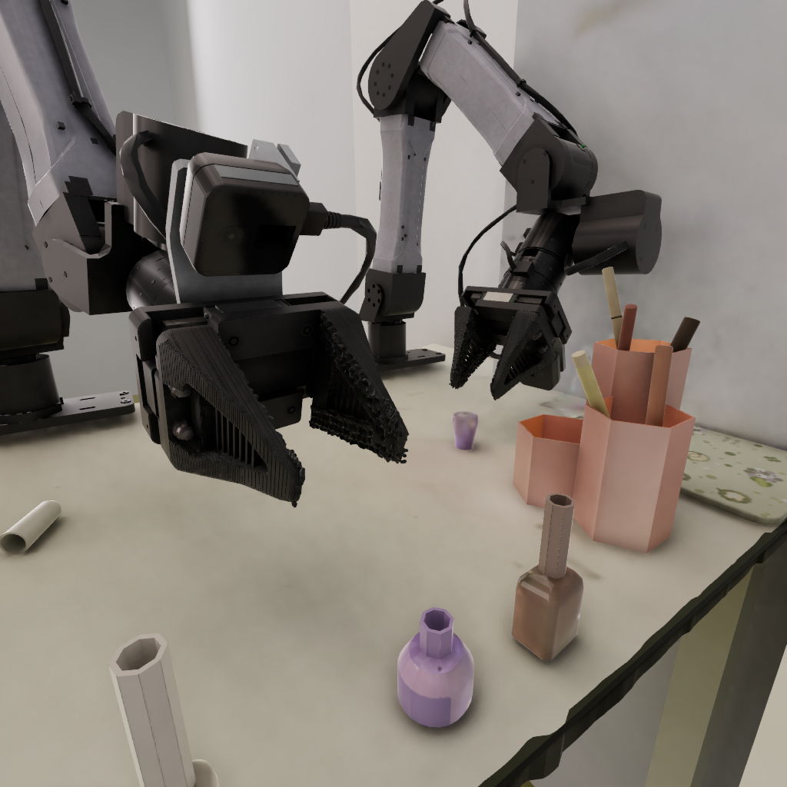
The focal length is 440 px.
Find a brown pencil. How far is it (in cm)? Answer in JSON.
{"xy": [658, 409], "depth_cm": 27.9}
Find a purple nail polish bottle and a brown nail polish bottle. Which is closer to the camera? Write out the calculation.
Purple nail polish bottle: at (434, 692), depth ≈ 16.7 cm
Brown nail polish bottle: at (540, 612), depth ≈ 19.6 cm
Compare the depths: 16.7 < 19.6
Closer: purple nail polish bottle
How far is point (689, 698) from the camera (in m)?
0.46
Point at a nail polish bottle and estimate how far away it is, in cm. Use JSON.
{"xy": [147, 728], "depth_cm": 10.3}
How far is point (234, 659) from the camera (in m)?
0.20
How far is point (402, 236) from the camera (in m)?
0.60
